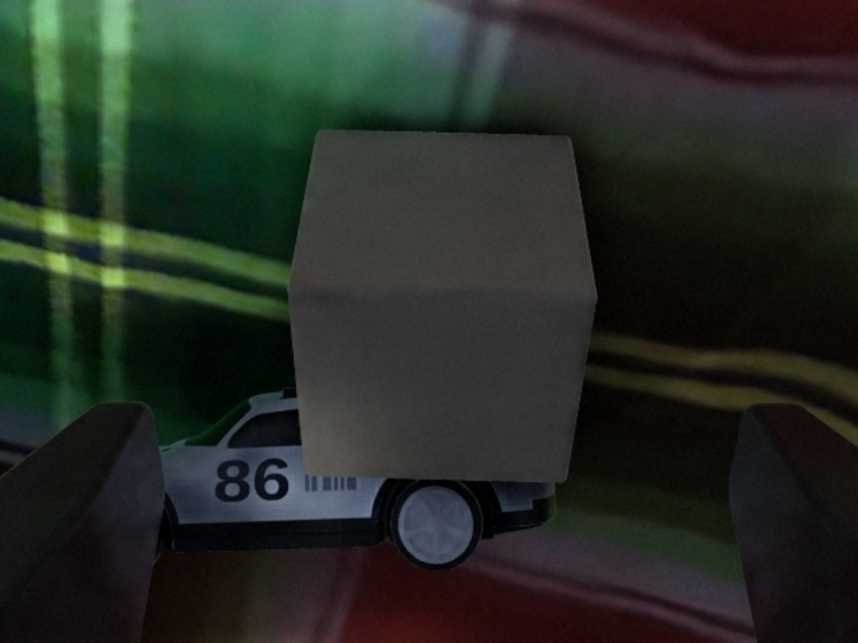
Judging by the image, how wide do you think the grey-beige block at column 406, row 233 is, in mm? Around 27 millimeters, I'd say.
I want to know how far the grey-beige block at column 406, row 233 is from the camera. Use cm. It's about 9.5 centimeters away.
